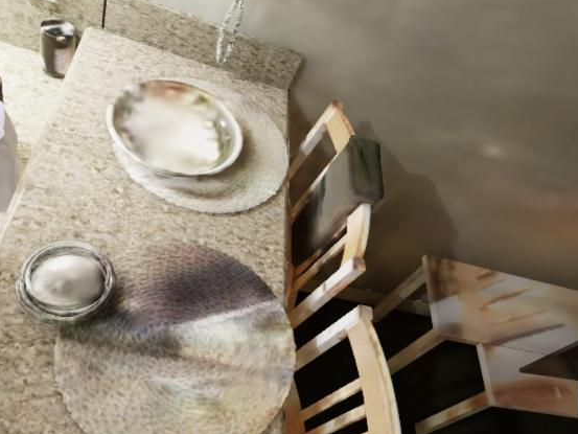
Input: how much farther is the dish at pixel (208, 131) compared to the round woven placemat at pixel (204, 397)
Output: Around 0.3 m, I think.
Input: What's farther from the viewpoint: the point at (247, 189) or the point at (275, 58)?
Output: Farther: the point at (275, 58)
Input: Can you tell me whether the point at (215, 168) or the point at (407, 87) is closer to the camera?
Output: The point at (215, 168) is closer to the camera.
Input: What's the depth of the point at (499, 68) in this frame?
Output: The depth is 1.3 m.
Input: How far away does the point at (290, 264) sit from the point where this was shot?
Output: It's roughly 1.3 m from the lens.
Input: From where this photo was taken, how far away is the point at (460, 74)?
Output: The camera is 1.3 m from the point at (460, 74).
